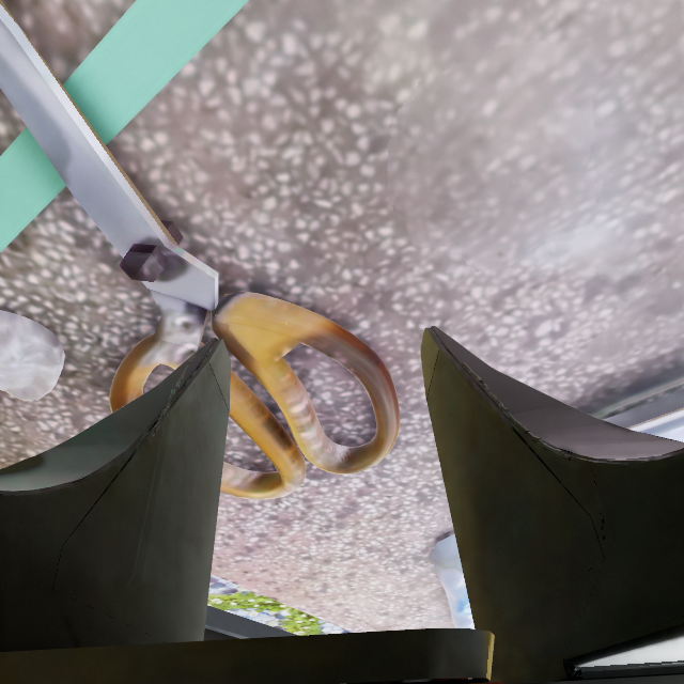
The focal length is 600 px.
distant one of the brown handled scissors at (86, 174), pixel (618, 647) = brown handled scissors at (86, 174)
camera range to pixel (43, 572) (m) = 0.061
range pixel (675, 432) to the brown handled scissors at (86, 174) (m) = 0.224
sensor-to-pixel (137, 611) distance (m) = 0.086
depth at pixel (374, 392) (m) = 0.211
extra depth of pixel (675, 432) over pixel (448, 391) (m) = 0.106
